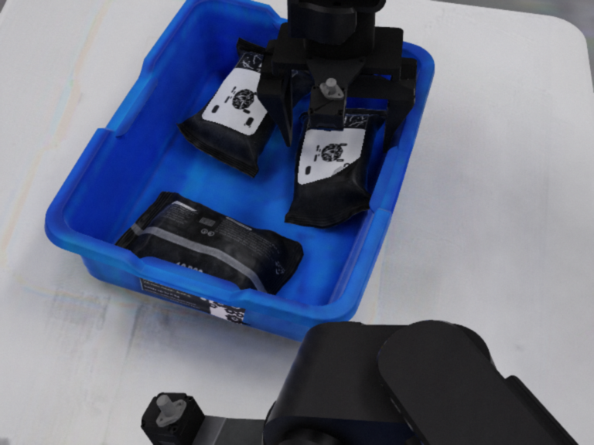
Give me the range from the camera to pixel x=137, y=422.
67 cm
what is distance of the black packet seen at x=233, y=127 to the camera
82 cm
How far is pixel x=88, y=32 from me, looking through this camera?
94 cm
